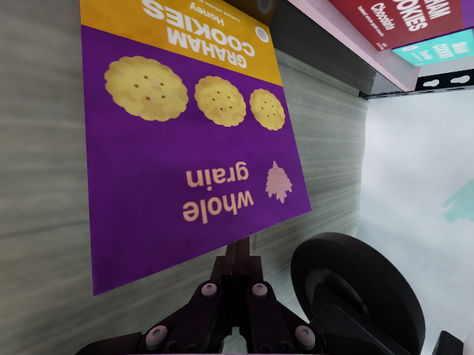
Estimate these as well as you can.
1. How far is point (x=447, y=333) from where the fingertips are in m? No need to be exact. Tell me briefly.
approx 0.31 m
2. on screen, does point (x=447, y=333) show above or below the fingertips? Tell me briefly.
In the photo, point (x=447, y=333) is below the fingertips.
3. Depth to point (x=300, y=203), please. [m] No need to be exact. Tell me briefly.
I'd say 0.13 m.
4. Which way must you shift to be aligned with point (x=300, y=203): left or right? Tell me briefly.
Point (x=300, y=203)? right.
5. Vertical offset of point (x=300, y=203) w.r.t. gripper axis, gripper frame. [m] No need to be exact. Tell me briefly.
0.03 m up relative to the gripper axis.
